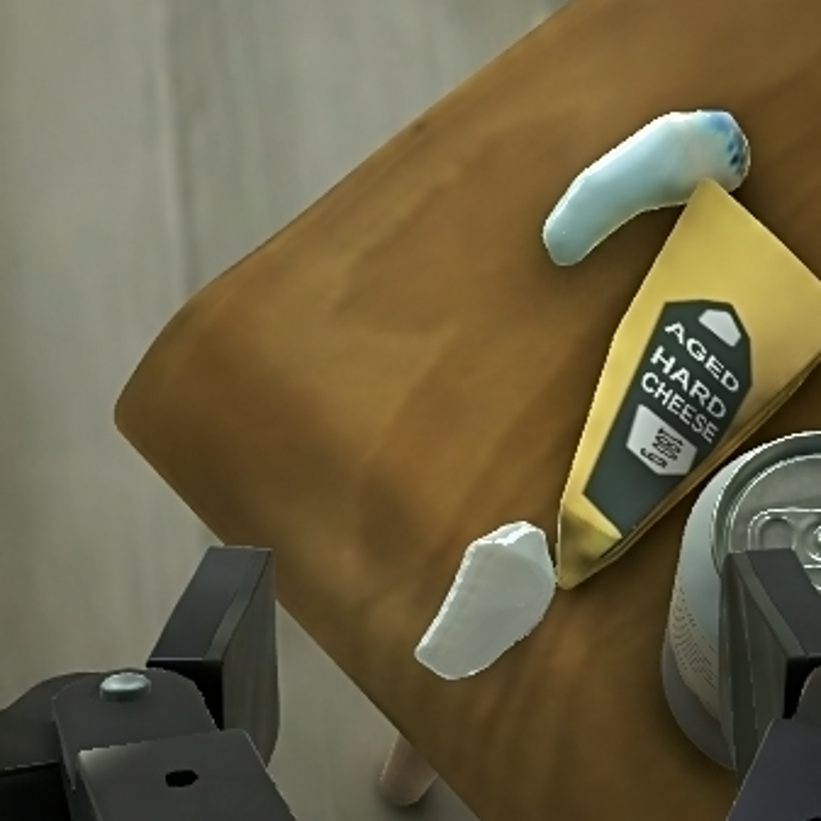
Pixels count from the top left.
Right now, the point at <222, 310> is 0.366 meters from the gripper tips.
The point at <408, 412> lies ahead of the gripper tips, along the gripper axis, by 0.335 meters.
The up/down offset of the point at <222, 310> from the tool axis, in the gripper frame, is 0.021 meters down.
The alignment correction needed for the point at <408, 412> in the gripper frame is 0.028 meters left and 0.051 meters down.
